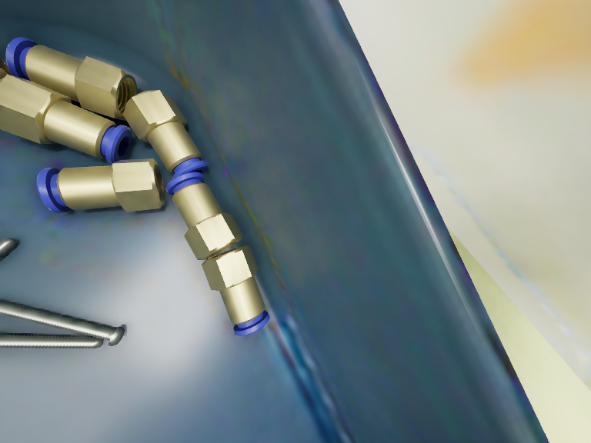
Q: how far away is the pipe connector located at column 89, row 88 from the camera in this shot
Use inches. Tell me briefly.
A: Somewhere near 2.6 inches.
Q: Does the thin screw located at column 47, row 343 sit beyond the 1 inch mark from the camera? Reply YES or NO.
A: YES.
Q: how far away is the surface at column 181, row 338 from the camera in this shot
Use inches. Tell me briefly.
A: It's about 3.0 inches away.
